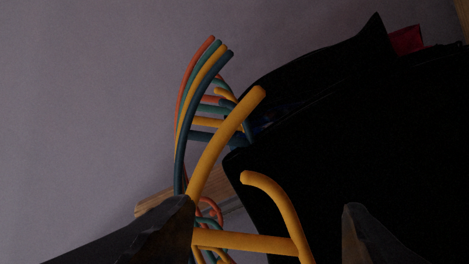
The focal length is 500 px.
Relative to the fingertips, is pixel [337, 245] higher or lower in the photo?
lower
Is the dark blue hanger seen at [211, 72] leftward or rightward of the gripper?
left
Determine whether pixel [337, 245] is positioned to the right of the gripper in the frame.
yes
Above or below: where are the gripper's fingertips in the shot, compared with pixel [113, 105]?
below
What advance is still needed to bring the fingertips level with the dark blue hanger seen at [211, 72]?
210 millimeters
